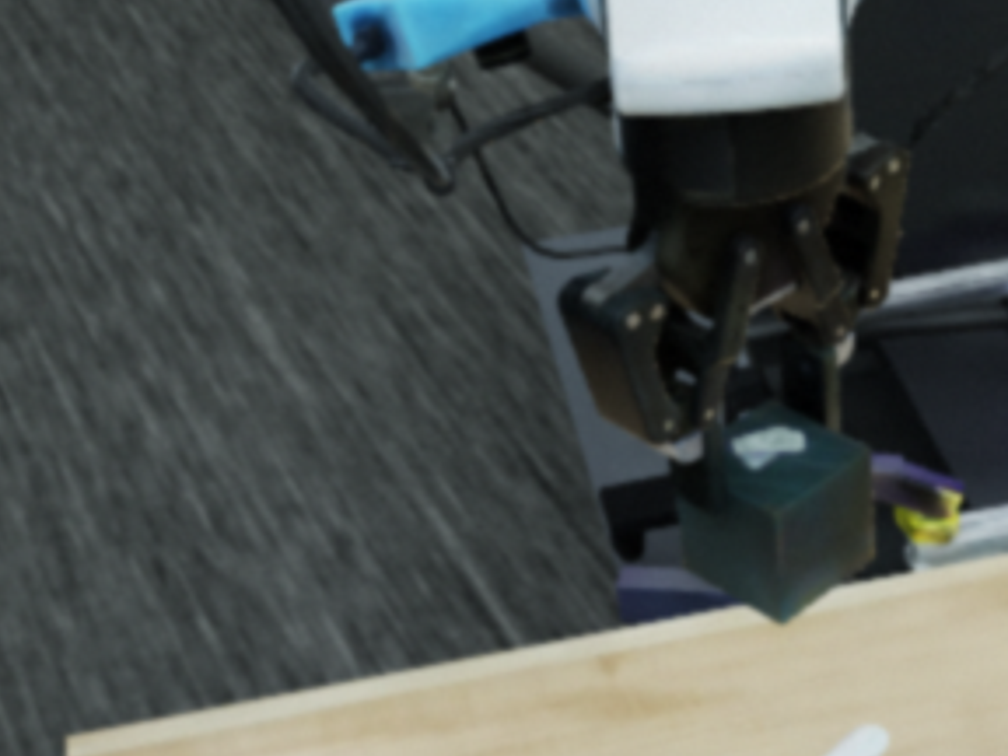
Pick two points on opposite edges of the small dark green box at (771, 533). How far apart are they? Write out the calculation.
Actual size ≈ 6.9 cm
Edge pixels: (734, 598), (832, 431)
Size in pixels = √((832 - 734)² + (598 - 431)²) = 194 px
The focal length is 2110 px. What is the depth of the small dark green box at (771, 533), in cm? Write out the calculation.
Distance = focal length × actual size / size in pixels = 2110 × 6.9 / 194 = 75.0 cm
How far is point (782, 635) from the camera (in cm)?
110.4
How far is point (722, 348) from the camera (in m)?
0.682
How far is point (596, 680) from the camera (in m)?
1.081
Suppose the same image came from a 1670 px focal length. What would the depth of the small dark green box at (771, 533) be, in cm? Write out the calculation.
Distance = focal length × actual size / size in pixels = 1670 × 6.9 / 194 = 59.4 cm
